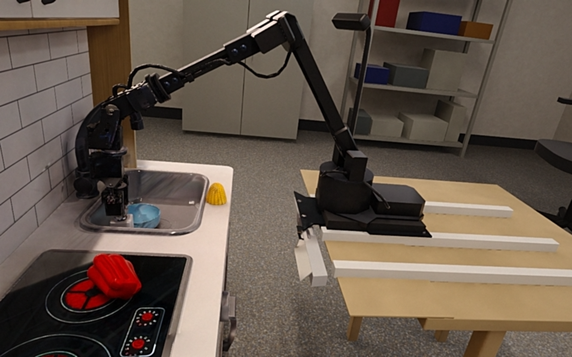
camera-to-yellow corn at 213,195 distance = 715 millimetres
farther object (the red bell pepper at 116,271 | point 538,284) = point 538,284
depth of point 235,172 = 2348 millimetres
